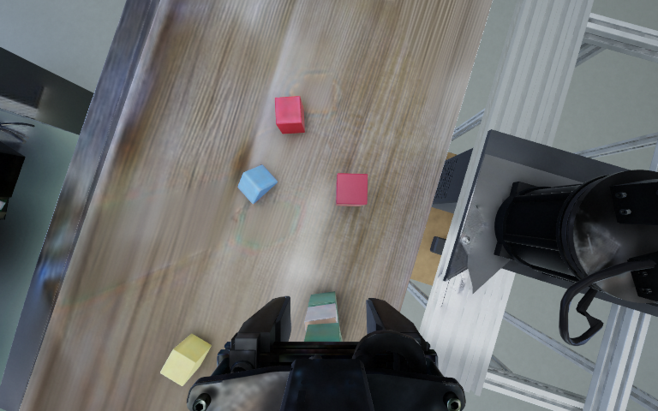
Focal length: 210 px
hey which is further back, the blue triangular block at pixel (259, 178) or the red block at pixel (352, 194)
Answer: I'd go with the blue triangular block.
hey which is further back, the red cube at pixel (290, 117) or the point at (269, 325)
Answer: I'd go with the red cube at pixel (290, 117).
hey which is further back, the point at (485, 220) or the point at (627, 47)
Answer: I'd go with the point at (627, 47).
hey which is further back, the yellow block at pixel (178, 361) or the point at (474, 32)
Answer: I'd go with the point at (474, 32).
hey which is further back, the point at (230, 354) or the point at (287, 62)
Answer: I'd go with the point at (287, 62).
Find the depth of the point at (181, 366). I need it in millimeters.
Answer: Roughly 227 millimeters.
